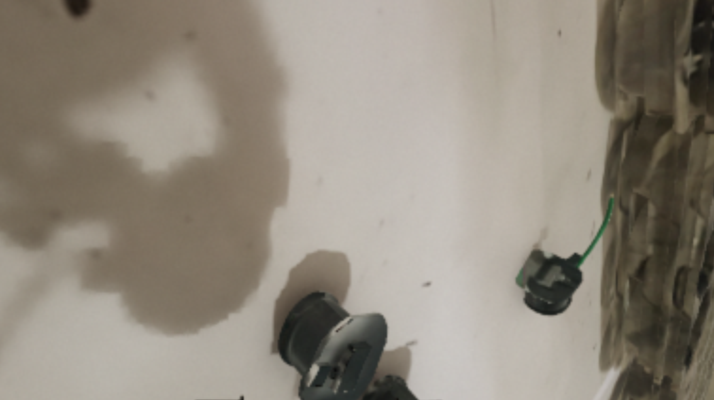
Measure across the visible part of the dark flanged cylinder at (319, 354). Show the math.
Actual size ≈ 3.7 cm
Edge pixels: (279, 338), (373, 376)
Apparent size = √((373 − 279)² + (376 − 338)²) = 101 px
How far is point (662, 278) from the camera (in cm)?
37.0
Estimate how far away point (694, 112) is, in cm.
24.6
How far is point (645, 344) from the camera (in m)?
0.433
